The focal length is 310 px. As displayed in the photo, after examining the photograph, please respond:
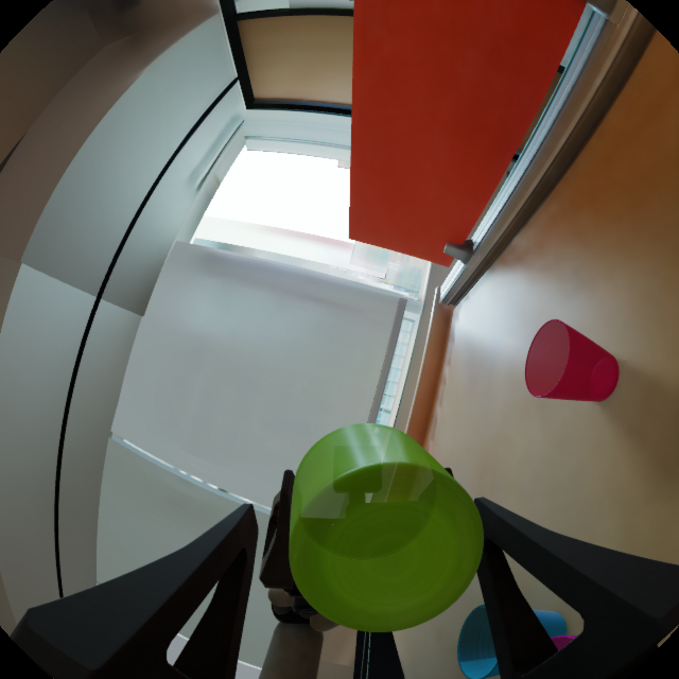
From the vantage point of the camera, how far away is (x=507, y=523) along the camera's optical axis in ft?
0.21

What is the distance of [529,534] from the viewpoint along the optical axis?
5.4 centimetres

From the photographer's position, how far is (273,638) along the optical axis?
0.20 metres

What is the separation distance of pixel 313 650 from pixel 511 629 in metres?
0.28

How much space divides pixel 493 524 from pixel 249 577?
75mm

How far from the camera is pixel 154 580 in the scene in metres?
0.04

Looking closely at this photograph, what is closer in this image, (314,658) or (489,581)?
(489,581)

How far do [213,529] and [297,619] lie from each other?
27.5cm

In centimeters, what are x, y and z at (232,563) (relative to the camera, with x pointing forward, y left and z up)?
(7.0, 3.2, -6.6)

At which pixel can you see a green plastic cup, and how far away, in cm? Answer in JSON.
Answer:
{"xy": [406, 550], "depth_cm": 6.3}

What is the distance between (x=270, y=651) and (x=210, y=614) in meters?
0.28

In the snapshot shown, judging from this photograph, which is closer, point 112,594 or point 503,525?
point 112,594

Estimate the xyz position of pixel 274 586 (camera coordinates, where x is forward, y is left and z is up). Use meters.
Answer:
(0.135, 0.038, -0.144)

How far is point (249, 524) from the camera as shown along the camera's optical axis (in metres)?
0.08

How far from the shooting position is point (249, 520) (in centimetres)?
8.0

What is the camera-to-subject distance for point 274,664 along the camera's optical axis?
17.2cm

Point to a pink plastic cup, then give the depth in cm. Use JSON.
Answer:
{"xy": [584, 361], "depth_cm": 20.8}

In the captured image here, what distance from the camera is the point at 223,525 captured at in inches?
2.62

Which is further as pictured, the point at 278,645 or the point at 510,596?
the point at 278,645
